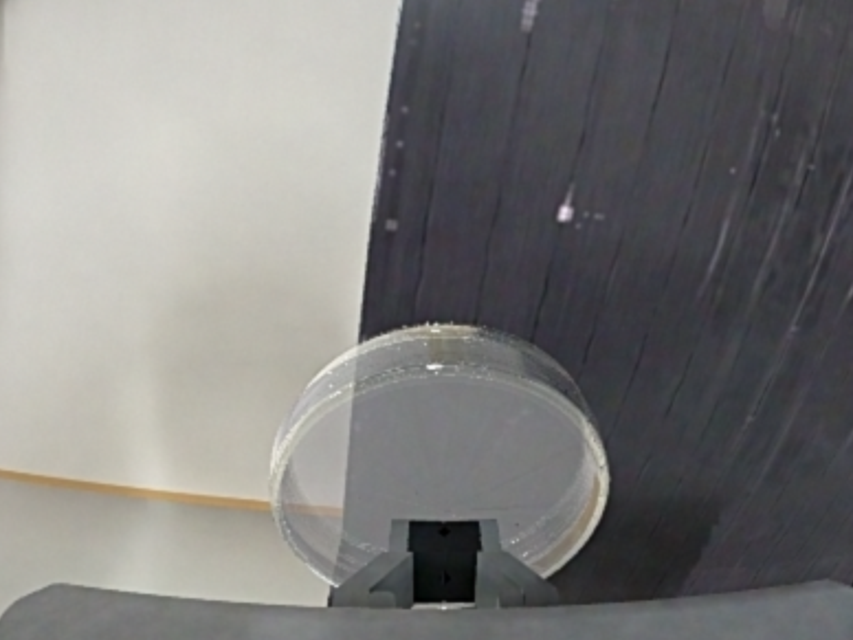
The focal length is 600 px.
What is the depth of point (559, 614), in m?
0.114
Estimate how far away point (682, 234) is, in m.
0.140
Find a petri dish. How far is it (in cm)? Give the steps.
Location: (333, 469)
Endpoints: (270, 466), (604, 452)
Size in the image = sqrt((604 - 270)**2 + (466 - 452)**2) = 334 px
True size ~ 8.6 cm
Distance from the camera = focal length * true size / size in the image = 600 * 8.6 / 334 = 15.4 cm
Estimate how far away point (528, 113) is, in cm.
12.3
